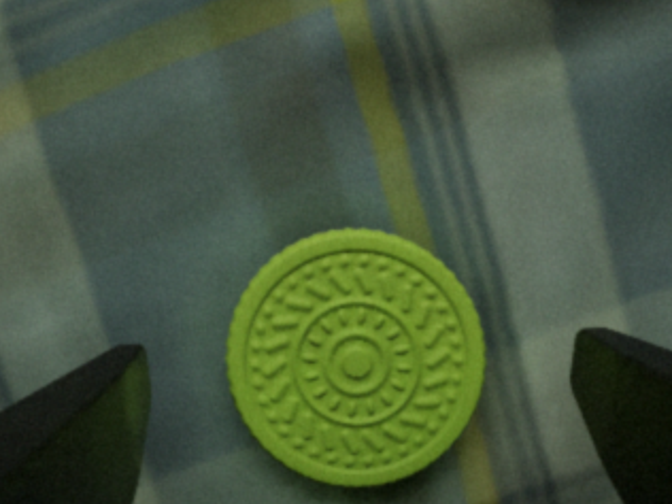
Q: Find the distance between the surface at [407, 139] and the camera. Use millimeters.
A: Measured from the camera, the surface at [407, 139] is 123 millimeters away.
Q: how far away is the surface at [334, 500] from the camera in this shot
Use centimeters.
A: Looking through the camera, the surface at [334, 500] is about 12.7 centimeters away.
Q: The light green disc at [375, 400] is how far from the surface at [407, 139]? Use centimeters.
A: As the crow flies, the surface at [407, 139] to the light green disc at [375, 400] is 4.5 centimeters.
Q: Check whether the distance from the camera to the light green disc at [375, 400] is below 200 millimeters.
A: Yep.
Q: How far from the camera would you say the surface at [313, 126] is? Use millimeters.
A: The surface at [313, 126] lies at roughly 121 millimeters from the camera.
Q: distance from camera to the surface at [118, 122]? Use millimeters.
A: The z-distance from the camera to the surface at [118, 122] is 119 millimeters.
